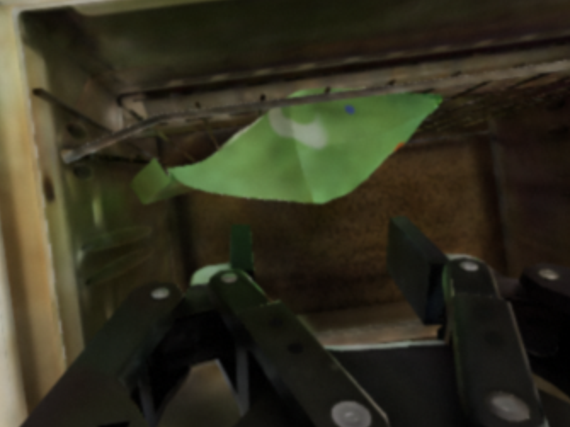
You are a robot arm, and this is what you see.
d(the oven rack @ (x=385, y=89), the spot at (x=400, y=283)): 0.067m
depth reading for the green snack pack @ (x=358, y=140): 0.144m
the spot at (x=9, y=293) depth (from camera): 0.117m
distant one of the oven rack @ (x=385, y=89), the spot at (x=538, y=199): The spot at (x=538, y=199)
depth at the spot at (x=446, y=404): 0.085m
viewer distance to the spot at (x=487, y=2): 0.173m
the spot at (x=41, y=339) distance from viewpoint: 0.119m
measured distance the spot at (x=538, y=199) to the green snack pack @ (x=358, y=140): 0.221m
